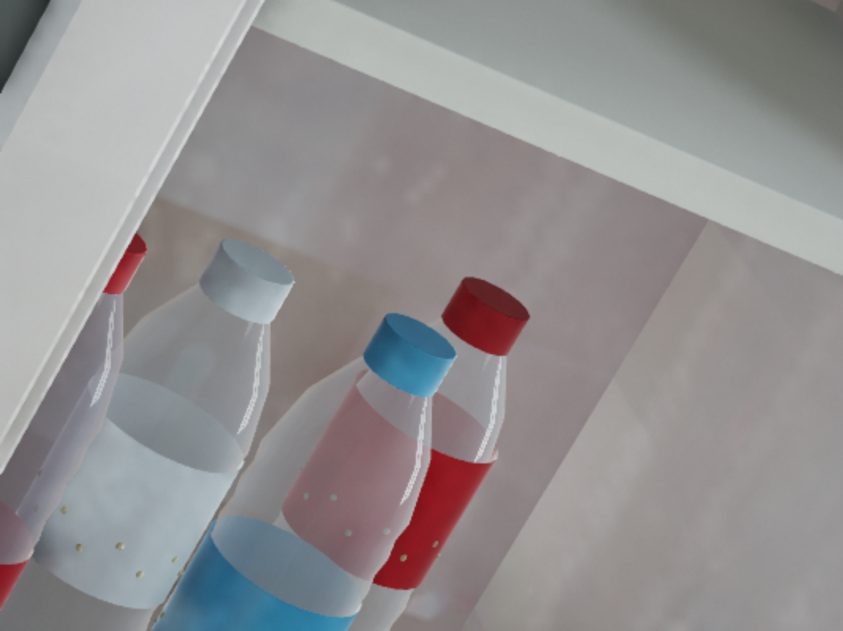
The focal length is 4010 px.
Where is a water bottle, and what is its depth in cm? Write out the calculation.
Location: (359, 427)
Endpoints: (238, 482), (381, 566)
Size in pixels = sqrt((381 - 238)**2 + (566 - 482)**2) = 166 px
Physical size ~ 6.0 cm
Distance from the camera = focal length * physical size / size in pixels = 4010 * 6.0 / 166 = 144.9 cm
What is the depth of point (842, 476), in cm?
150.9
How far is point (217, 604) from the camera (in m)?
1.452
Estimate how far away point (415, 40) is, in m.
1.258
